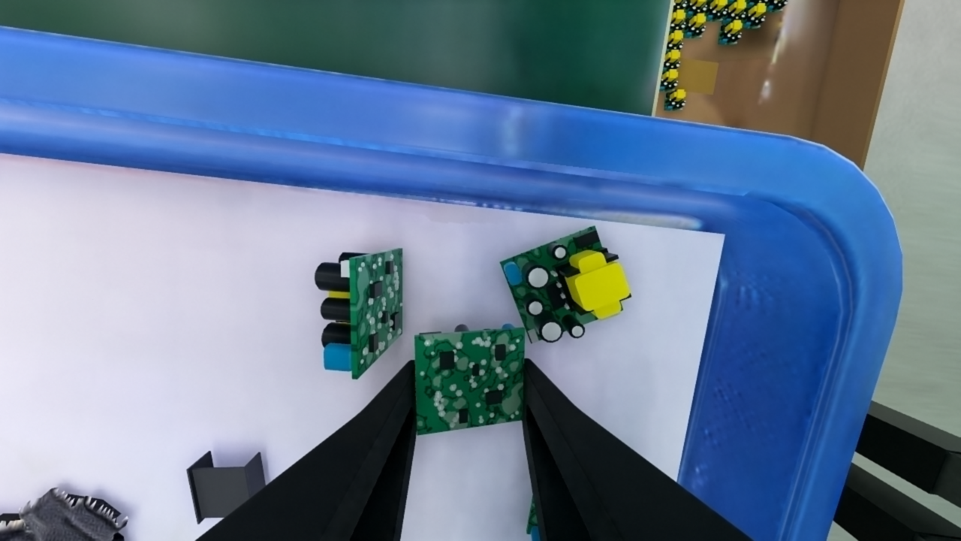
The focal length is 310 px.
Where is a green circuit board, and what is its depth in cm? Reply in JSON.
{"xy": [470, 390], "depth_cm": 9.8}
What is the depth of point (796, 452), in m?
0.101
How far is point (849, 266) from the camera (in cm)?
8.9
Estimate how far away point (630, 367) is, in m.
0.116
